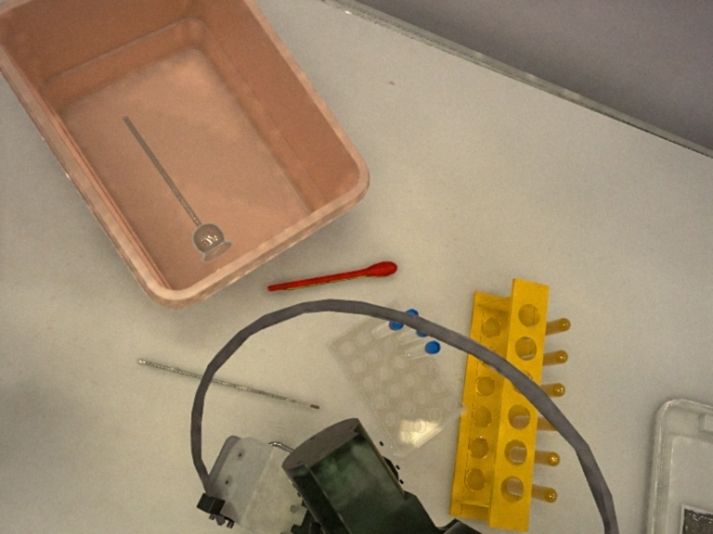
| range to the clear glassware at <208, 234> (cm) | 60.0 |
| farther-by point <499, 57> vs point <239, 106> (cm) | 12.1 |
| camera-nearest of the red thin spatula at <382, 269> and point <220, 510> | point <220, 510> |
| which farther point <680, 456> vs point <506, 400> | point <680, 456> |
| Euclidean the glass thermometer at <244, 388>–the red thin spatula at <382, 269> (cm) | 18.9 |
